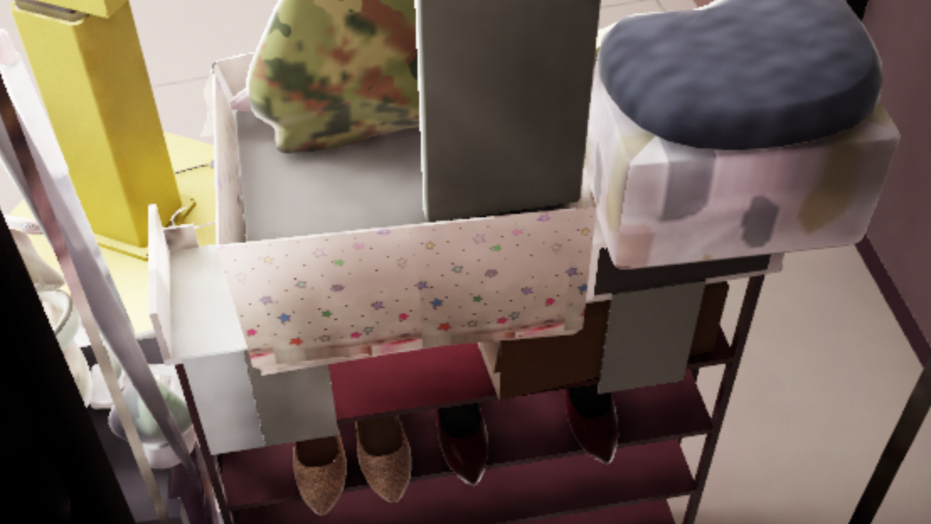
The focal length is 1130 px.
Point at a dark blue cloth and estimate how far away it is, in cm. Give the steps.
Pixel: (755, 95)
Endpoints: (621, 111), (866, 31)
Apparent size = sqrt((866 - 621)^2 + (111 - 31)^2) = 258 px
Physical size ≈ 26.9 cm
Distance = focal length * physical size / apparent size = 1130 * 26.9 / 258 = 117.8 cm
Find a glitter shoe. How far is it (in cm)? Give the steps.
Pixel: (383, 465)
Endpoints: (360, 464), (410, 457)
Apparent size = sqrt((410 - 360)^2 + (464 - 457)^2) = 50 px
Physical size ≈ 6.9 cm
Distance = focal length * physical size / apparent size = 1130 * 6.9 / 50 = 155.9 cm
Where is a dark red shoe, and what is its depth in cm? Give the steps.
Pixel: (472, 443)
Endpoints: (441, 449), (488, 442)
Apparent size = sqrt((488 - 441)^2 + (449 - 442)^2) = 48 px
Physical size ≈ 6.5 cm
Distance = focal length * physical size / apparent size = 1130 * 6.5 / 48 = 153.0 cm
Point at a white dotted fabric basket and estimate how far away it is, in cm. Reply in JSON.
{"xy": [409, 265], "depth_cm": 116.1}
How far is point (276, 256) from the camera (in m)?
1.121
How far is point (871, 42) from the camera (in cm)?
115.4
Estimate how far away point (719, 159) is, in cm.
111.1
